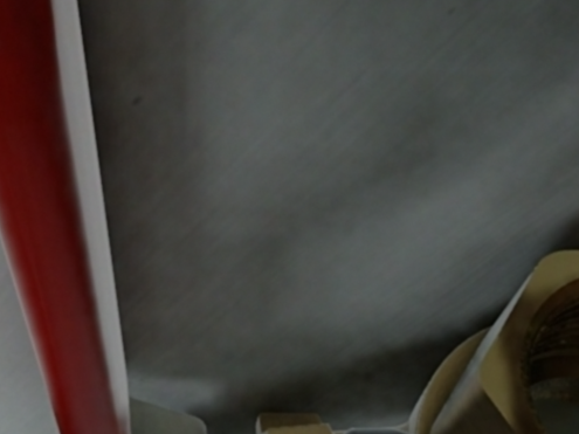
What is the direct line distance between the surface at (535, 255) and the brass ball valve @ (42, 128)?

It comes to 68mm.

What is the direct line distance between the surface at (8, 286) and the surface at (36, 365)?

It comes to 14mm.

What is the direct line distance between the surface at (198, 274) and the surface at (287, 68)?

It comes to 23mm.

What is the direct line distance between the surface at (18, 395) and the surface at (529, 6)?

It comes to 53mm.

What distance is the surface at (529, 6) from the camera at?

I'd say 64mm.

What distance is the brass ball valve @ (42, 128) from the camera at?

I'd say 34mm.

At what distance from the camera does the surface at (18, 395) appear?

Its depth is about 87mm.

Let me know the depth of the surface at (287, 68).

Estimated at 61mm.

